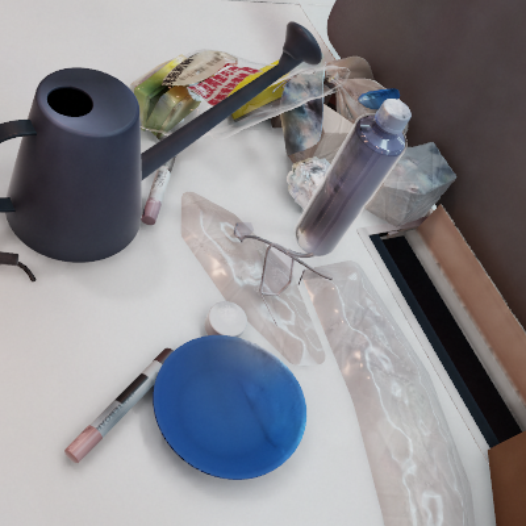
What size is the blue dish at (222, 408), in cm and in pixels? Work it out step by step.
True size ≈ 15.6 cm
Edges: (158, 372), (299, 443)
Size in the image = √((299 − 158)² + (443 − 372)²) = 158 px
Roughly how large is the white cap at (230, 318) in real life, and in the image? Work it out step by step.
True size ≈ 4.5 cm
Edges: (206, 317), (246, 320)
Size in the image = √((246 − 206)² + (320 − 317)²) = 40 px
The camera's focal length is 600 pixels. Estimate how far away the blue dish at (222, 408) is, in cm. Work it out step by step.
Distance = focal length × true size ÷ size in the image = 600 × 15.6 ÷ 158 = 59.2 cm
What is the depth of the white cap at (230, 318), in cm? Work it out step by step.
Distance = focal length × true size ÷ size in the image = 600 × 4.5 ÷ 40 = 67.5 cm
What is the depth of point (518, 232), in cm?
76.4
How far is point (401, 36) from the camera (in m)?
0.883
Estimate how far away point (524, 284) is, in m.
0.771
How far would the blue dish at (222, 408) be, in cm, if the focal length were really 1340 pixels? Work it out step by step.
Distance = focal length × true size ÷ size in the image = 1340 × 15.6 ÷ 158 = 132.3 cm
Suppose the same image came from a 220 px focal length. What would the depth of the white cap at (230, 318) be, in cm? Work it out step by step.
Distance = focal length × true size ÷ size in the image = 220 × 4.5 ÷ 40 = 24.8 cm
